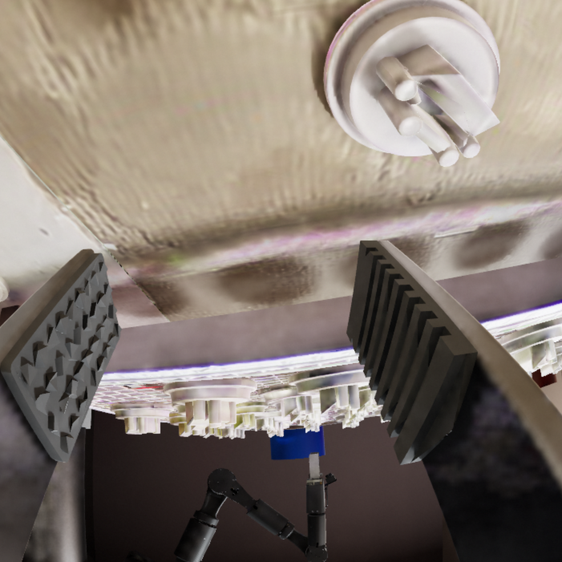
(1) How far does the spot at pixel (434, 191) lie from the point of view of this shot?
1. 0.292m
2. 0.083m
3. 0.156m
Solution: 3
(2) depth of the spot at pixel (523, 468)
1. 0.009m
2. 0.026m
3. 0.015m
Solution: 2
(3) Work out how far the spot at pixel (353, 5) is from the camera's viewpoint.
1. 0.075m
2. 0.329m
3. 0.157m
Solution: 1
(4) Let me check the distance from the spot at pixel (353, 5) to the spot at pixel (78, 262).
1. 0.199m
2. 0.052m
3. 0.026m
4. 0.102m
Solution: 4
